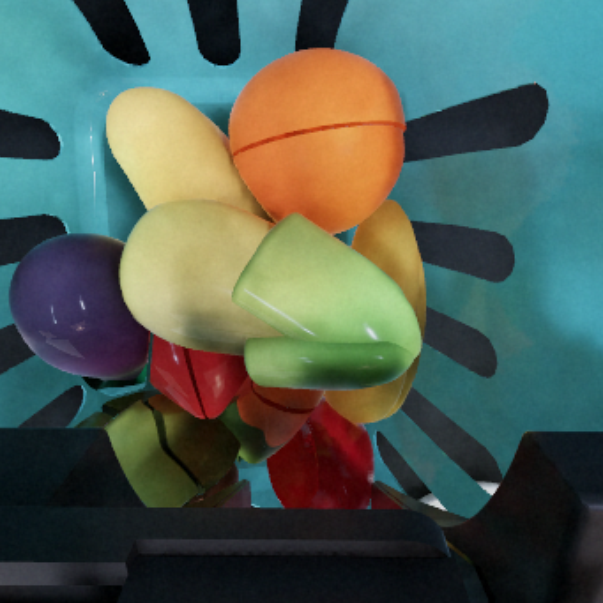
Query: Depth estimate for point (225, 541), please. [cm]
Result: 3.9 cm
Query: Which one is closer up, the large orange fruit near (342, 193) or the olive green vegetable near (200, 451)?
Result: the large orange fruit
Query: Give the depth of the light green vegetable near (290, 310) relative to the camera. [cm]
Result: 9.1 cm
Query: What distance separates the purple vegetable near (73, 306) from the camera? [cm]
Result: 9.9 cm
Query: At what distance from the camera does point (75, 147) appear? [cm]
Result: 13.9 cm
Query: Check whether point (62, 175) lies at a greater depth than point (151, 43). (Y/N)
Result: Y
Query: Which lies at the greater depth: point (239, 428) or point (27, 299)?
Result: point (239, 428)
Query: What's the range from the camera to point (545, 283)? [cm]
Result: 8.5 cm
